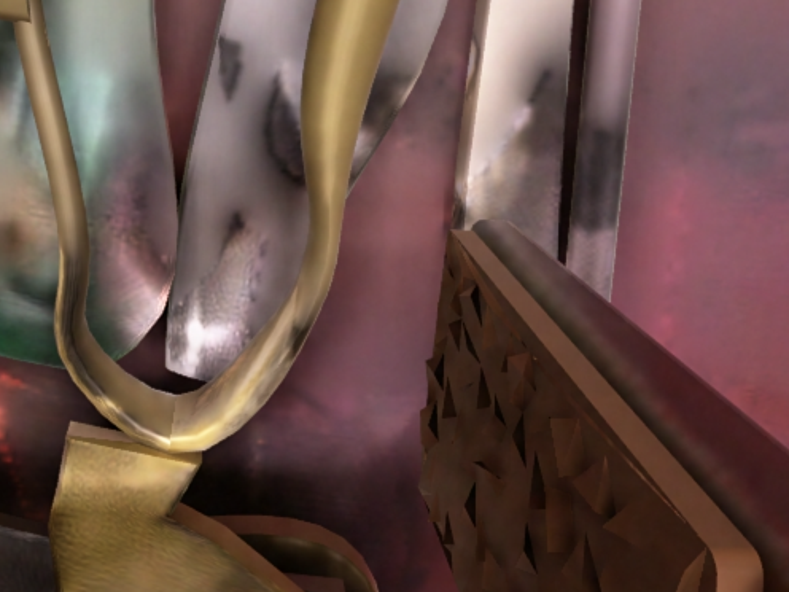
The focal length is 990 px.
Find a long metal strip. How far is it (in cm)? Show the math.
Location: (514, 40)
Endpoints: (475, 2), (572, 8)
Size in the image = sqrt((572 - 475)^2 + (8 - 2)^2) = 97 px
True size ≈ 1.1 cm
Distance from the camera = focal length * true size / size in the image = 990 * 1.1 / 97 = 11.2 cm
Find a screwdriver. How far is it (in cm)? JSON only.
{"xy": [608, 16], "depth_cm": 11.2}
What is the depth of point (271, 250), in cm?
11.4
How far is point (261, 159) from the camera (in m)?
0.11
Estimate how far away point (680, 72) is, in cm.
12.5
